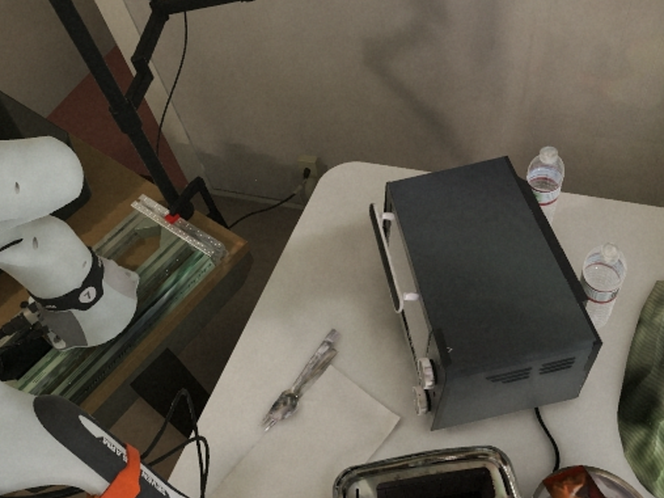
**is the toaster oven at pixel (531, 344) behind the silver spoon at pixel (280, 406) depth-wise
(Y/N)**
N

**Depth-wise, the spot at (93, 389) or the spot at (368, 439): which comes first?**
spot at (368, 439)

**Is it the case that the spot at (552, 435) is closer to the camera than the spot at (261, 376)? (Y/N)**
Y

